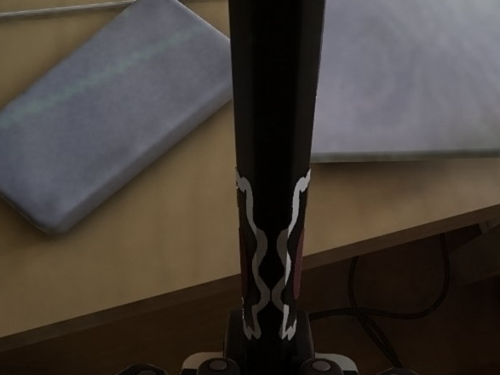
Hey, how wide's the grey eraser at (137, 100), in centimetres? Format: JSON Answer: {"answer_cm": 6}
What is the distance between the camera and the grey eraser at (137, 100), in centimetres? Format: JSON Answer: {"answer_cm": 20}
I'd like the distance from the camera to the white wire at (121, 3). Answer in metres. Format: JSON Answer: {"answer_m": 0.23}
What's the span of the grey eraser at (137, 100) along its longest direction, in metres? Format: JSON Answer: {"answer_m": 0.11}
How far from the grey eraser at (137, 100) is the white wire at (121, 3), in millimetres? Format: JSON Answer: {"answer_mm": 60}
